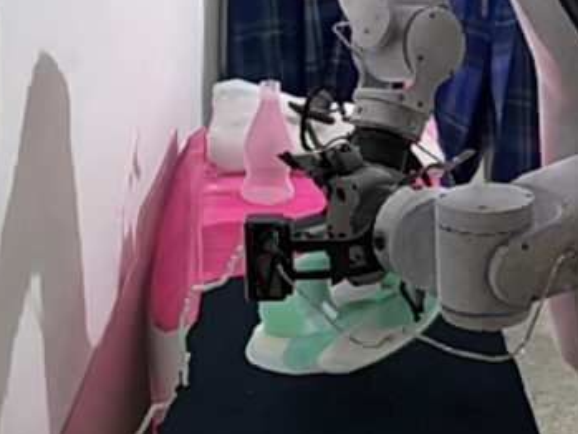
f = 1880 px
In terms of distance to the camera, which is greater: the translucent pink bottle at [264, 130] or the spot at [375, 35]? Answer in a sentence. Looking at the translucent pink bottle at [264, 130] and the spot at [375, 35], the one further back is the translucent pink bottle at [264, 130].
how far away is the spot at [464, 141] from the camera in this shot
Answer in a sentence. From the viewpoint of this photo, the spot at [464, 141] is 2.91 m away.
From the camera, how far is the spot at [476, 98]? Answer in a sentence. The distance from the camera to the spot at [476, 98] comes out to 2.89 m.
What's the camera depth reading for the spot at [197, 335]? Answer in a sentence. Along the camera's viewing axis, the spot at [197, 335] is 2.06 m out.
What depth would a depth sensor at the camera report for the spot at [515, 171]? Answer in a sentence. In this image, the depth of the spot at [515, 171] is roughly 2.91 m.
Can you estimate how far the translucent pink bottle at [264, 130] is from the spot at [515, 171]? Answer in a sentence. The actual distance between the spot at [515, 171] and the translucent pink bottle at [264, 130] is close to 0.63 m.
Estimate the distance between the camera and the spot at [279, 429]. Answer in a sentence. Relative to the camera, the spot at [279, 429] sits at a depth of 1.86 m.
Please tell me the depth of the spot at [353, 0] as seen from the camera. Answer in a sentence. The z-distance from the camera to the spot at [353, 0] is 1.92 m.
